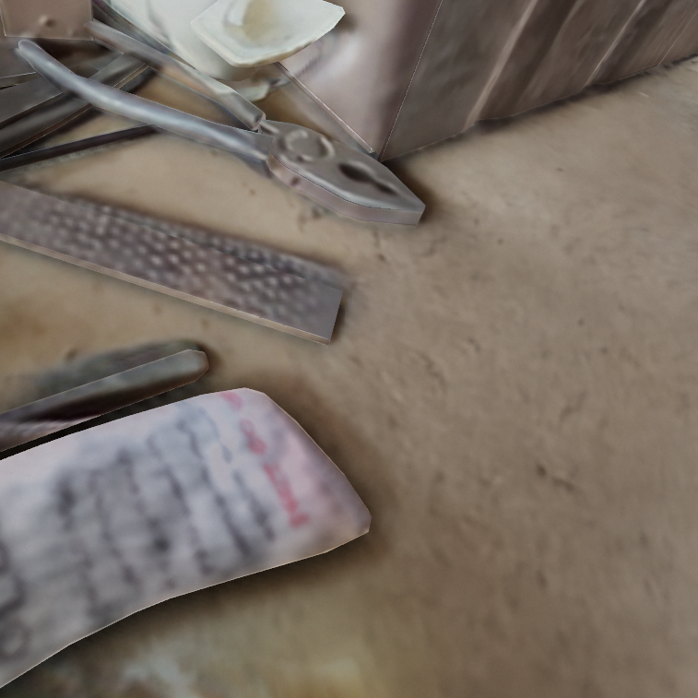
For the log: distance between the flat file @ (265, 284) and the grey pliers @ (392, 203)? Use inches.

Roughly 3.2 inches.

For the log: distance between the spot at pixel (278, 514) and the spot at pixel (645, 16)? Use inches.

Roughly 17.3 inches.

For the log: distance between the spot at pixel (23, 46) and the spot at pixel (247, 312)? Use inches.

Roughly 7.9 inches.

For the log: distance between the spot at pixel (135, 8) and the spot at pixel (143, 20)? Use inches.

Roughly 0.3 inches.

